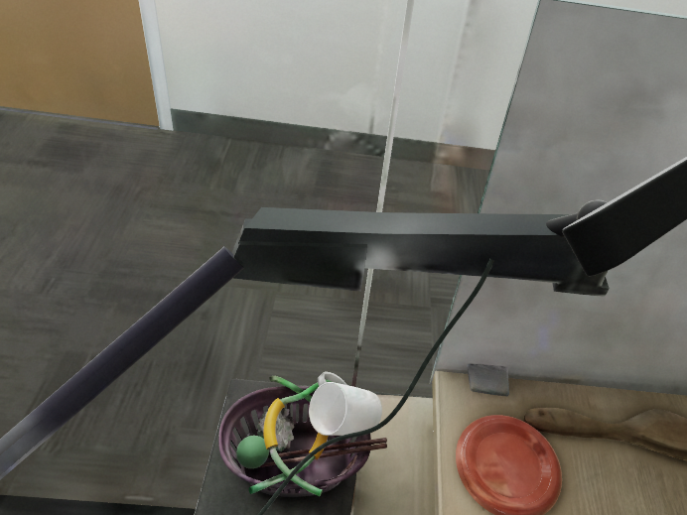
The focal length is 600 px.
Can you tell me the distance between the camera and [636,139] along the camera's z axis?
630mm

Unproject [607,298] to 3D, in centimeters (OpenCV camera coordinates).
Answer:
(35.8, 5.6, 78.5)

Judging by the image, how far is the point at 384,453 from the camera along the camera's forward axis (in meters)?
0.967

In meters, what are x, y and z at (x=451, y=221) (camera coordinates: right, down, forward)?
(0.084, -0.028, 0.459)

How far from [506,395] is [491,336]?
3.62 inches

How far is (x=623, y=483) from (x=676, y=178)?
571 millimetres

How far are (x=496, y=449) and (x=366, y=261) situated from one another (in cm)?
45.4

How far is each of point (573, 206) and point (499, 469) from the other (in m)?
0.357

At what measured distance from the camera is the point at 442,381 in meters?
0.873

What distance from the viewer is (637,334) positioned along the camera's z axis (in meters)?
0.828

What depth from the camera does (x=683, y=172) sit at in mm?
361

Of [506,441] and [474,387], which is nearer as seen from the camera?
[506,441]

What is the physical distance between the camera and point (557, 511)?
2.438 feet

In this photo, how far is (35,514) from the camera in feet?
4.690

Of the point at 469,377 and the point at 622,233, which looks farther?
the point at 469,377

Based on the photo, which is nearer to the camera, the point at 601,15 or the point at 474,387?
the point at 601,15

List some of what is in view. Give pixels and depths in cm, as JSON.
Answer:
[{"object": "brown wooden utensil", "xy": [686, 442], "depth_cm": 81.1}, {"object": "white cup", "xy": [336, 406], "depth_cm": 90.5}, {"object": "red plate", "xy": [498, 463], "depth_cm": 78.2}]

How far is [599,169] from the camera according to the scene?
0.657 metres
